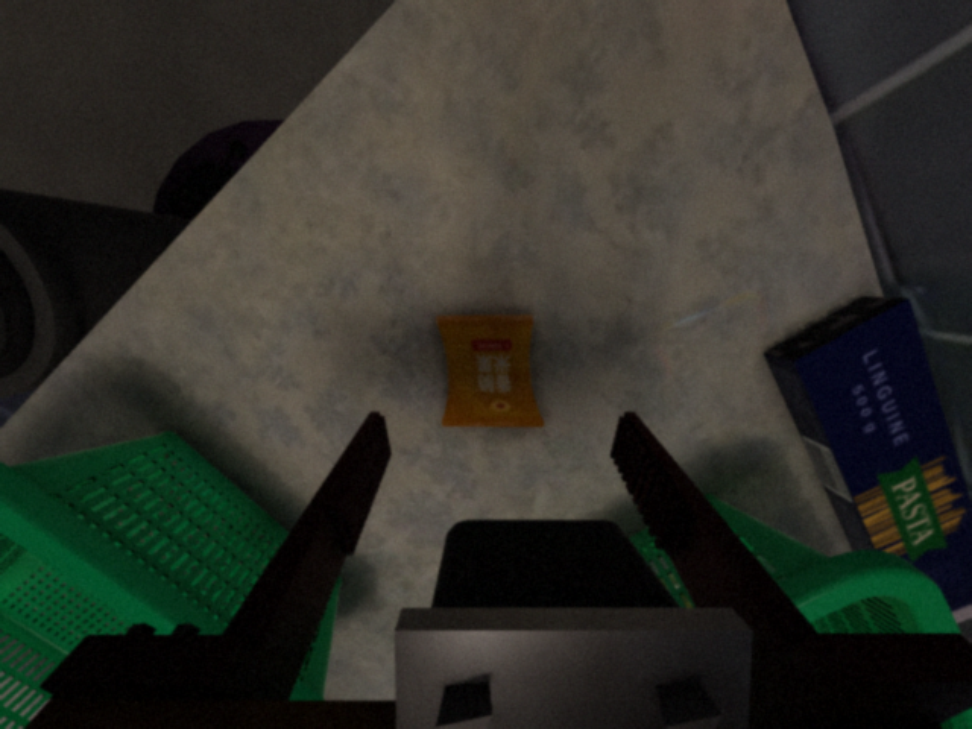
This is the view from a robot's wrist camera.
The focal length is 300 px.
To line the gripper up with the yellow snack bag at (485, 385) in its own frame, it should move 1 cm to the left and 2 cm down.
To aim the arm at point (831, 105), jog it 21 cm to the right and 14 cm up.
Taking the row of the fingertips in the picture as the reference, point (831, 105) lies above it.
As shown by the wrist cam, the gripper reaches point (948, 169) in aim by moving up.
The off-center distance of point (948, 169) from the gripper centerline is 22 cm to the right.
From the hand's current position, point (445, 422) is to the left.
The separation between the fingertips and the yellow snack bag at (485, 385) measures 7 cm.
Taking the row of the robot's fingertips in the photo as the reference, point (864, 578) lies below it.
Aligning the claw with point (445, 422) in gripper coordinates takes 4 cm to the left and 5 cm down.
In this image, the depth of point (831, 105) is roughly 19 cm.
